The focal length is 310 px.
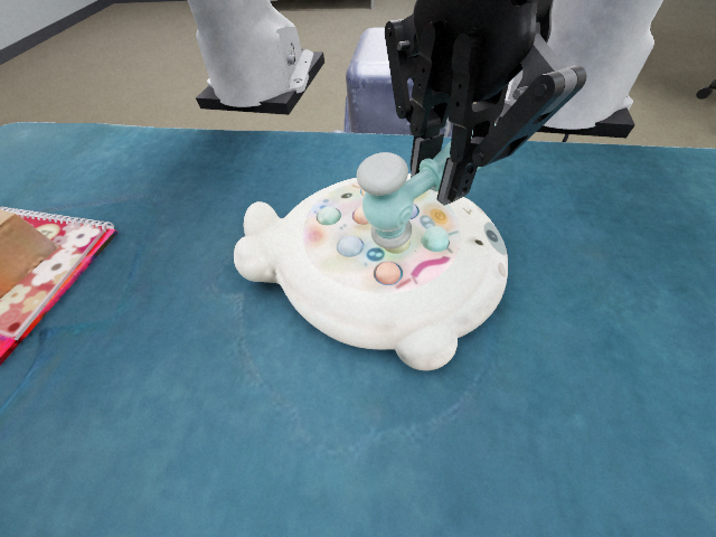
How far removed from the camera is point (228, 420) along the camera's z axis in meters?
0.247

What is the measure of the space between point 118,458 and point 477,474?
10.54 inches

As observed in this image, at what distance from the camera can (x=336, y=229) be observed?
291mm

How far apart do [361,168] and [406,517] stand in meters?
0.232

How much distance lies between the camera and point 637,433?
0.735ft

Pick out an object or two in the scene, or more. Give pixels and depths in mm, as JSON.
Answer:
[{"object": "mint green toy hammer", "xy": [376, 173], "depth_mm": 196}, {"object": "red spiral notebook", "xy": [82, 245], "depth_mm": 357}]

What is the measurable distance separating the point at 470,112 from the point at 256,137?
395mm

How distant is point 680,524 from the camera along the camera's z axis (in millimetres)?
195

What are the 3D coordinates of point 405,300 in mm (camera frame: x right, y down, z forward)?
(37, 25, 244)

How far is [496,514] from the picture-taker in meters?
0.203

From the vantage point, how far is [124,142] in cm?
50.0

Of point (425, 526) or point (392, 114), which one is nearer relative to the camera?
point (425, 526)

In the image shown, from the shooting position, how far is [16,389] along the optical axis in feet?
0.896

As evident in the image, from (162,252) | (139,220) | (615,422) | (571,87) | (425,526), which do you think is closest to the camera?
(571,87)

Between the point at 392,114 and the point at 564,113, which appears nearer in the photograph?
the point at 564,113

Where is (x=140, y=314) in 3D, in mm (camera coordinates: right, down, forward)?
(-218, 46, 310)

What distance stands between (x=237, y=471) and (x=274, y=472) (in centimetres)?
2.8

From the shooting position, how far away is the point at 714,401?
23.3 cm
